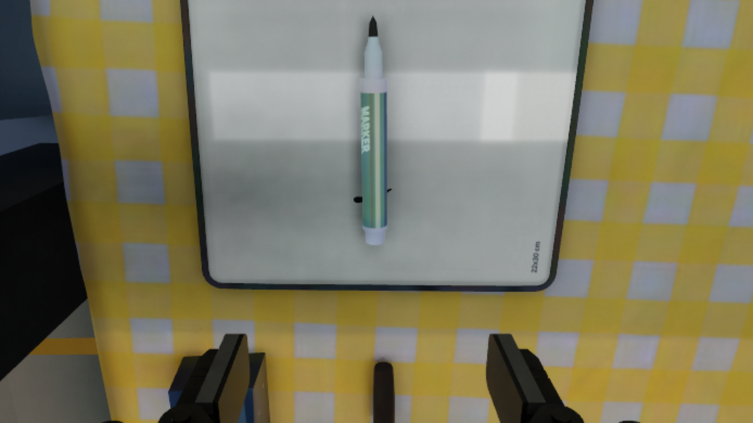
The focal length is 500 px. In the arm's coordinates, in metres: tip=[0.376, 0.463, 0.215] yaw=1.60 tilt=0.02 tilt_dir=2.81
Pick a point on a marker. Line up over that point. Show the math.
Marker: at (371, 143)
Spot straight below the gripper: (363, 225)
Error right in the picture ≈ 0.005 m
Error up in the picture ≈ 0.052 m
Picture right, in the arm's axes = (cos(yaw), sin(yaw)) = (cos(1.60), sin(1.60)) = (-0.029, 1.000)
Picture up, in the arm's axes = (-sin(yaw), cos(yaw)) = (-1.000, -0.029)
Move = error right * picture right + error up * picture up = 0.005 * (-0.029, 1.000) + 0.052 * (-1.000, -0.029) = (-0.052, 0.003) m
New position = tip + move = (0.376, 0.463) + (-0.052, 0.003) = (0.324, 0.466) m
Length of the move = sqrt((-0.052)^2 + 0.003^2) = 0.052 m
Lined up before moving (within 0.02 m)? 0.052 >= 0.02, so no
